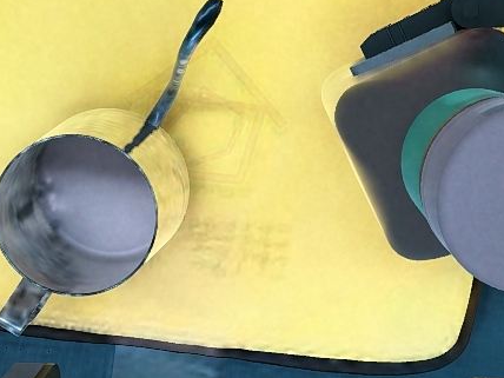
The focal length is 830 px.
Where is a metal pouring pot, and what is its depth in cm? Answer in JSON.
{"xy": [45, 201], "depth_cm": 39.1}
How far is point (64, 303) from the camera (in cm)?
40.0
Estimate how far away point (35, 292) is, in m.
0.338
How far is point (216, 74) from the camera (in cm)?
38.7
